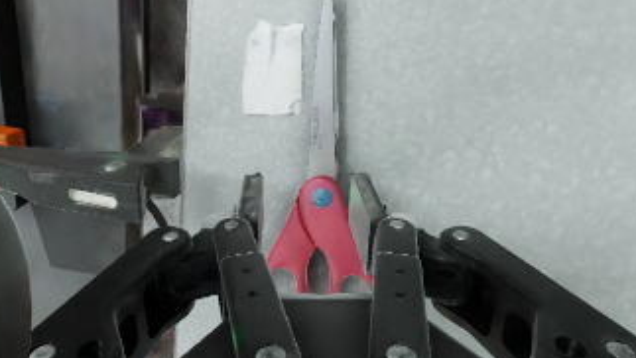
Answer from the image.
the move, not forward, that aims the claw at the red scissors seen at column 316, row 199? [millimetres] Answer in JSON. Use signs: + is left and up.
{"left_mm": -4, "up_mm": -5}

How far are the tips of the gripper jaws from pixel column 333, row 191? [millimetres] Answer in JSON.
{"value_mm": 14}

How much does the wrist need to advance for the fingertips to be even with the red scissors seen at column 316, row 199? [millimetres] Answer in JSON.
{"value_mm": 6}

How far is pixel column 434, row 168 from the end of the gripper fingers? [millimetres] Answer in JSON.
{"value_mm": 58}

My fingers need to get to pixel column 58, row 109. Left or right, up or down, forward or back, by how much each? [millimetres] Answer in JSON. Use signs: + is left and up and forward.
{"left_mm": 113, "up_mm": 31, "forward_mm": 26}

